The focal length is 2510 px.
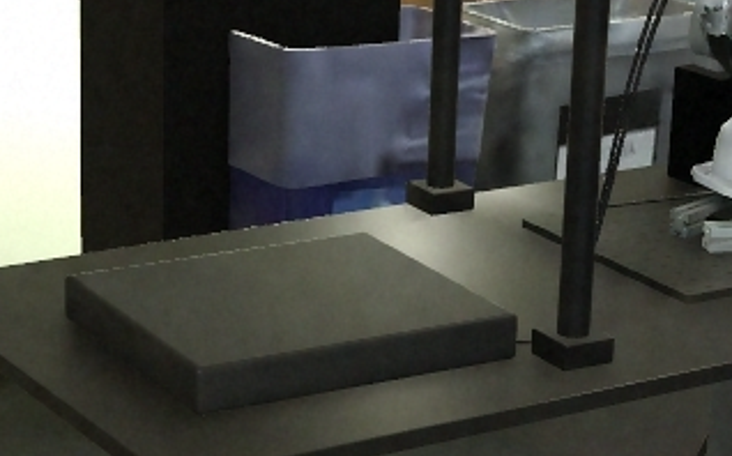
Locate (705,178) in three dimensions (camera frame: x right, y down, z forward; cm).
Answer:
(38.1, -5.6, 281.1)

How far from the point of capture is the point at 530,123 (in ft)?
16.192

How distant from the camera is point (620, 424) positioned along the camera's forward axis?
4968 millimetres

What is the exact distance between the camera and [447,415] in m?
2.307

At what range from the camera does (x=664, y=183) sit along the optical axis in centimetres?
305.9

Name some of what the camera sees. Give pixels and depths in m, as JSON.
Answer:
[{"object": "dark grey slab", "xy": [242, 325], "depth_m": 2.385}]

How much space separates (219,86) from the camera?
15.663 ft

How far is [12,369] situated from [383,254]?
42.3cm

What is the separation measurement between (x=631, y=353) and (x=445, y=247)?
1.213ft

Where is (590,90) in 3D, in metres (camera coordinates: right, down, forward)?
(0.211, -0.129, 2.364)

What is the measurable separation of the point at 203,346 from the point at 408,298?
0.807ft

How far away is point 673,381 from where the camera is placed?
242.8 centimetres

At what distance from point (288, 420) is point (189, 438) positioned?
0.328 ft

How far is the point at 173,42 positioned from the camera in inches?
184.90

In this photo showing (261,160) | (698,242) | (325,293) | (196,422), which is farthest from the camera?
(261,160)

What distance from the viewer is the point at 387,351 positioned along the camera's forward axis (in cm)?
237.1

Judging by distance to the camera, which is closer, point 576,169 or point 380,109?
point 576,169
